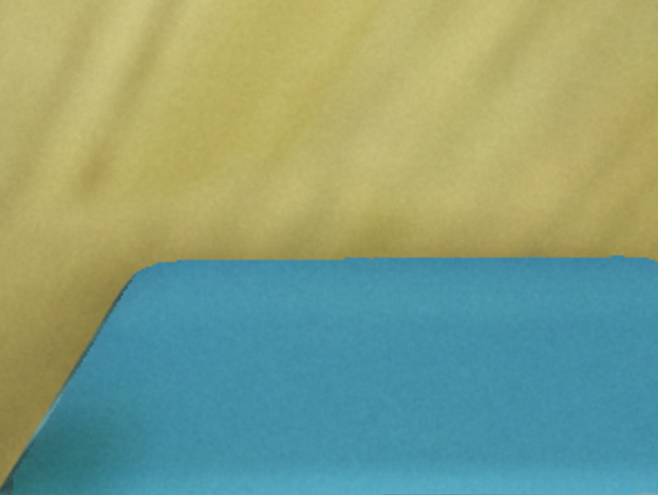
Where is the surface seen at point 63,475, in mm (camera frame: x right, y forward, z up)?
(-17, 76, -15)

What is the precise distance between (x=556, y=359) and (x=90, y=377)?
35 millimetres

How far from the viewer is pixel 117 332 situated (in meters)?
0.096

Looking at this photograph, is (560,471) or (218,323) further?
(218,323)

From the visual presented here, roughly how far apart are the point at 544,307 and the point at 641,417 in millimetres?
19

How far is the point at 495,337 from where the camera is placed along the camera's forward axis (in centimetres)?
9.1

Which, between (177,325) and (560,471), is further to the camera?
(177,325)

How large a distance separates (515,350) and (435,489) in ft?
0.063

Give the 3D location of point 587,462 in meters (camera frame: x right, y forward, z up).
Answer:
(0.016, 0.073, -0.014)

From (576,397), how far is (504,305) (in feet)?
0.055

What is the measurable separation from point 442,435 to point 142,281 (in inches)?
1.54

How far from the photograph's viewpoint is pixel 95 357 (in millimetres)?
92

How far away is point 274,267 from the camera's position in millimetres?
107

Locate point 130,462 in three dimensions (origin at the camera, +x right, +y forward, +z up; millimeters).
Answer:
(-13, 76, -14)

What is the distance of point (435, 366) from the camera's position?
8.7 cm

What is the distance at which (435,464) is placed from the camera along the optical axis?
0.074m

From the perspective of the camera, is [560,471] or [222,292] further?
[222,292]

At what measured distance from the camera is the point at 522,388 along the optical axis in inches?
3.25

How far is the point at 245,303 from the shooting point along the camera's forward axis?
0.099 metres

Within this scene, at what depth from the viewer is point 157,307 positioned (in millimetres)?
99
